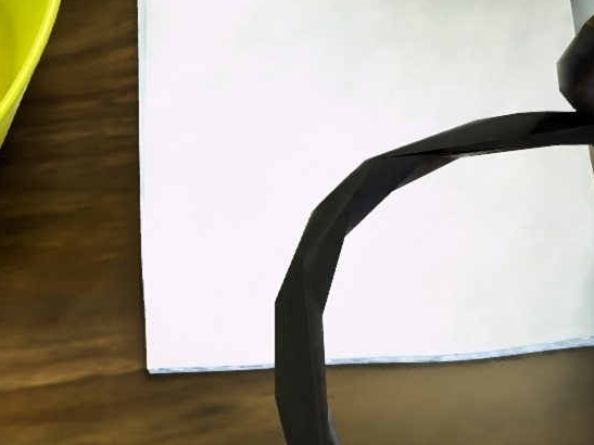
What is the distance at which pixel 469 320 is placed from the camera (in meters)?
0.299

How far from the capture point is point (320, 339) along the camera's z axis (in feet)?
0.346

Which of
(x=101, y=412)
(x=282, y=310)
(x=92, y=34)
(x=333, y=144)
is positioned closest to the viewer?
(x=282, y=310)

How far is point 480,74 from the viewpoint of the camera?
324 mm

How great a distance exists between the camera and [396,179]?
13.2cm

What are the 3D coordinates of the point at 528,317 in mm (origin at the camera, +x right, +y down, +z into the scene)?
(59, 24, 299)

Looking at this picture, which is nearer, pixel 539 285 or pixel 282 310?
pixel 282 310

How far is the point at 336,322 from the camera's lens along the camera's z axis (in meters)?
0.300

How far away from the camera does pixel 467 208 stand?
31.0 cm

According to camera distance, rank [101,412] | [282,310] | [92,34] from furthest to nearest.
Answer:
1. [92,34]
2. [101,412]
3. [282,310]

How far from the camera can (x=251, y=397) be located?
0.296 m

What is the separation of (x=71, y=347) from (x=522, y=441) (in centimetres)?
11.6

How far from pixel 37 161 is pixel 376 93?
96 mm

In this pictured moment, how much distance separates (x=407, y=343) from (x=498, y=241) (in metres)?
0.037

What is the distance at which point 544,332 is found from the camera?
29.7 cm

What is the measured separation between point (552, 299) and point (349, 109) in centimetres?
7.5

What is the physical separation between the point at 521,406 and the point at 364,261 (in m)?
0.054

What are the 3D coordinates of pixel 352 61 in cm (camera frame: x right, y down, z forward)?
(1.6, -4.5, 32.9)

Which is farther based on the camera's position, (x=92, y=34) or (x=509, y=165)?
(x=92, y=34)

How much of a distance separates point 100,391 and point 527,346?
0.356 ft

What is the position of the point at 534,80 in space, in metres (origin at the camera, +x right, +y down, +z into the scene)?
(0.065, -0.039, 0.323)

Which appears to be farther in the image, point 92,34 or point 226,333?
point 92,34

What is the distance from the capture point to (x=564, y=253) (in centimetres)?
30.4
